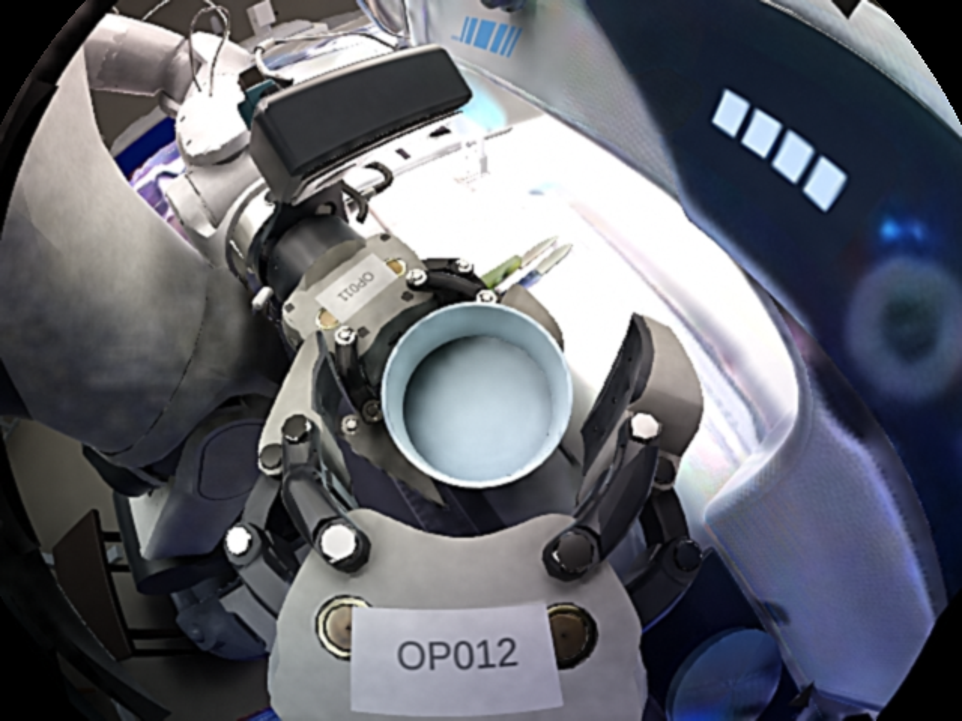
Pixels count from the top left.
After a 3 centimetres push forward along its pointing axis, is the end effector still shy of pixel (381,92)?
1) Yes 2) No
2
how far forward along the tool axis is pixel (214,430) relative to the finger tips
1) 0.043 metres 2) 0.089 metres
1
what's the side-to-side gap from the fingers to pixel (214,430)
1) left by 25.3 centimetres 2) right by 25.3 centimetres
1
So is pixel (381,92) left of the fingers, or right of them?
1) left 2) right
1
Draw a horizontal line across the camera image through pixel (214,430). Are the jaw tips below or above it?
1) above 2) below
1
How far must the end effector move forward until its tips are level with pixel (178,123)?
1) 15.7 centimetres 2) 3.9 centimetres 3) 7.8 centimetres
1
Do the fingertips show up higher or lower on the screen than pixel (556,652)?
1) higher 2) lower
1
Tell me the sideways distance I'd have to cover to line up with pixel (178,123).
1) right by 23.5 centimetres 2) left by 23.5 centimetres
2
